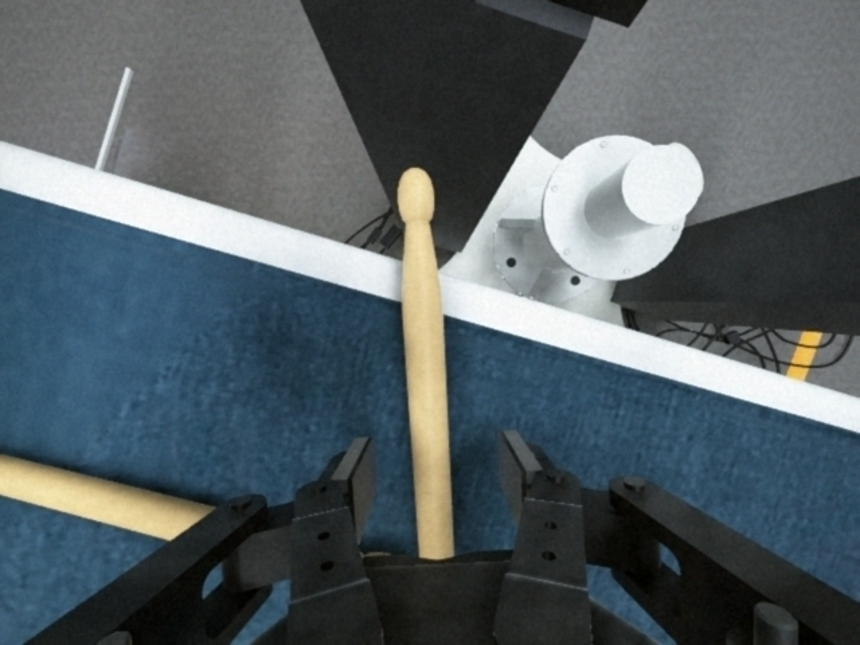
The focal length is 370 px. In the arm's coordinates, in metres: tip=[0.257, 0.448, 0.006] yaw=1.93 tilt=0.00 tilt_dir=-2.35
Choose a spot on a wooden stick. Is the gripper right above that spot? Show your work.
Wooden stick: pixel (425, 427)
Going straight down, the gripper lands at: (436, 455)
Offset right in the image ≈ -0.004 m
Offset up in the image ≈ 0.011 m
Image right, in the arm's axes = (cos(yaw), sin(yaw)) = (cos(1.93), sin(1.93)) = (-0.352, 0.936)
Image up, in the arm's axes = (-sin(yaw), cos(yaw)) = (-0.936, -0.352)
Move = offset right * image right + offset up * image up = -0.004 * (-0.352, 0.936) + 0.011 * (-0.936, -0.352) = (-0.009, -0.008) m
New position = tip + move = (0.257, 0.448) + (-0.009, -0.008) = (0.248, 0.440) m
Length of the move = sqrt((-0.009)^2 + (-0.008)^2) = 0.012 m
Lined up (within 0.02 m)? 0.012 < 0.02, so yes
